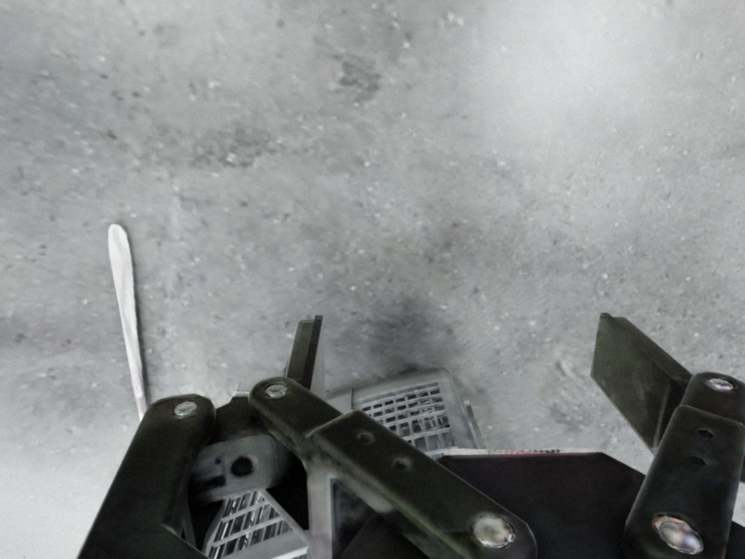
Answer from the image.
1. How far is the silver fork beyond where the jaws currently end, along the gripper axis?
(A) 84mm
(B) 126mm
(B)
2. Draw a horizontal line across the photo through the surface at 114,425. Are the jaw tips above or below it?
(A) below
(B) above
(B)
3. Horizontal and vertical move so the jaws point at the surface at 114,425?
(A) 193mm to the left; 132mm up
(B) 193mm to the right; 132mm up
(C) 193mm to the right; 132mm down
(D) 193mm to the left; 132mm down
(D)
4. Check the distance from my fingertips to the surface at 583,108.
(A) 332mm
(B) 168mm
(B)
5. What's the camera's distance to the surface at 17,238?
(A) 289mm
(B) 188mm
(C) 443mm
(A)
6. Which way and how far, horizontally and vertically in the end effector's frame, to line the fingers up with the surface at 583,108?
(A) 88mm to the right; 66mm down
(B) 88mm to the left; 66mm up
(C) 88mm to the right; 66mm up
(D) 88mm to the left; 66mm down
(C)
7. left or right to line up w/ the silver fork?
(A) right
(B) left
(B)
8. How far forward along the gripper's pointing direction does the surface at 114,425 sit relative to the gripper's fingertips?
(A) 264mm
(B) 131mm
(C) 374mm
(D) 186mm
(B)
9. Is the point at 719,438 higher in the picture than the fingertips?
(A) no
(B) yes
(A)
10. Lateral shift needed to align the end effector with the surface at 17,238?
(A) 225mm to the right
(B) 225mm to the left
(B)
